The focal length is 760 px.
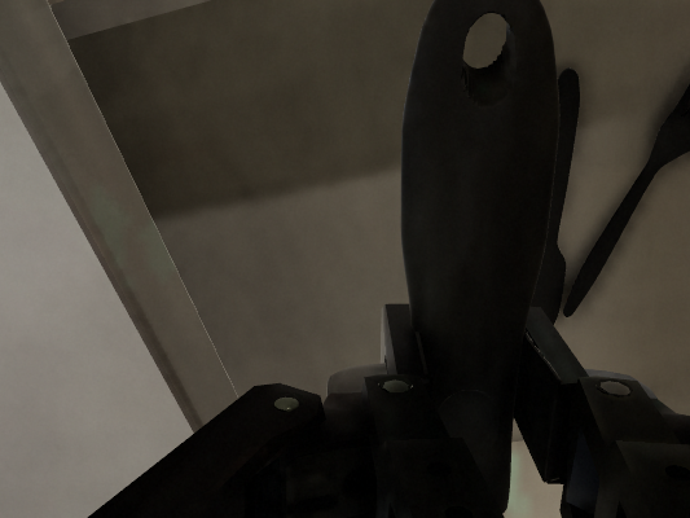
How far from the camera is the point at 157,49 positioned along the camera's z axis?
0.338 meters

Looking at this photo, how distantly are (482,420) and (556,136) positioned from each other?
0.061 m

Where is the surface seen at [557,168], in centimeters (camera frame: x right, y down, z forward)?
(10.1, -4.3, 36.3)

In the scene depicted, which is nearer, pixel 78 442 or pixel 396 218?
pixel 78 442

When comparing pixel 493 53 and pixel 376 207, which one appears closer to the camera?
pixel 493 53

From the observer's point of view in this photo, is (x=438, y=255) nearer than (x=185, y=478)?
No

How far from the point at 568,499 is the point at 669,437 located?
2.7 cm

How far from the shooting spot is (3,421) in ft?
0.819

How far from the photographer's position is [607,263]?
1.304ft

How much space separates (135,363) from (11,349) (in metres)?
0.038

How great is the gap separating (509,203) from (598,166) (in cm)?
24.3

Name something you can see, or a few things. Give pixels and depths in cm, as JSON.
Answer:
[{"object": "black plastic fork", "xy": [675, 128], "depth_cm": 34.2}]

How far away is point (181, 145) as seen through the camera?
0.366 m

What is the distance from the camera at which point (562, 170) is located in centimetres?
36.4

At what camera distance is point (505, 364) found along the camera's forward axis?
0.509ft

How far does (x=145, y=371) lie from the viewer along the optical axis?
234 mm

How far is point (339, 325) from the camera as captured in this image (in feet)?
1.405

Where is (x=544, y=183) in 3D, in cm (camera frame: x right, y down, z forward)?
(3.7, -1.4, 14.3)
